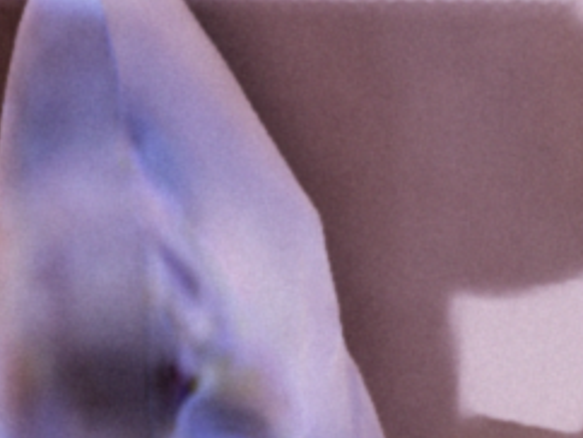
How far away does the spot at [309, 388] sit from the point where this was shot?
The distance from the camera to the spot at [309, 388] is 88 millimeters.

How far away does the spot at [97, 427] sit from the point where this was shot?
The distance from the camera to the spot at [97, 427] is 77 millimeters.

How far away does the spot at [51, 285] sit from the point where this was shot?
The distance from the camera to the spot at [51, 285] is 79 millimeters.

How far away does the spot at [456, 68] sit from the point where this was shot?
The distance from the camera to the spot at [456, 68] is 114 millimeters.

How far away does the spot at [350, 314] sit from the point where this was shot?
The distance from the camera to the spot at [350, 314] is 127 millimeters.

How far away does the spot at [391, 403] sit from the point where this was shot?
The distance from the camera to the spot at [391, 403] is 132 millimeters.

